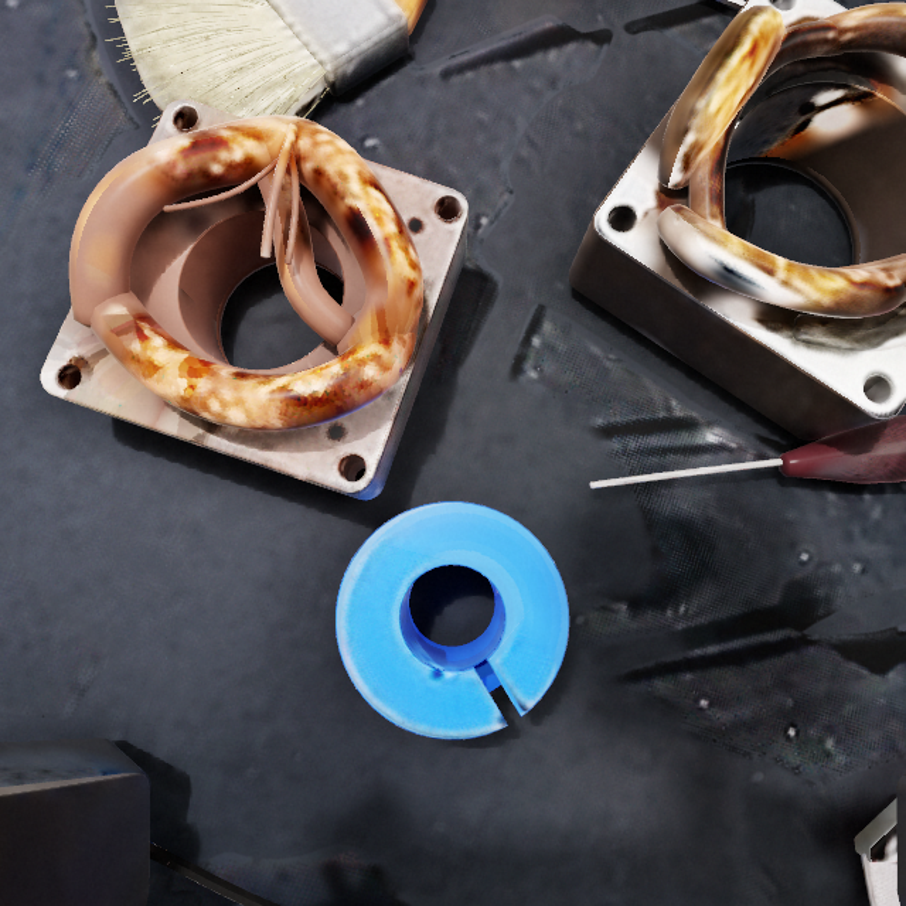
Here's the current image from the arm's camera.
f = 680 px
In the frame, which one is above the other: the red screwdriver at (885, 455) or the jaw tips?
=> the red screwdriver at (885, 455)
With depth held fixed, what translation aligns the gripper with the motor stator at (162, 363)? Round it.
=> 3 inches left, 2 inches up
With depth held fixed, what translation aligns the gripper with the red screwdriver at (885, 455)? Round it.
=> 4 inches right, 2 inches up
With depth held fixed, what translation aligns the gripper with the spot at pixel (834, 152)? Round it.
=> 4 inches right, 5 inches up
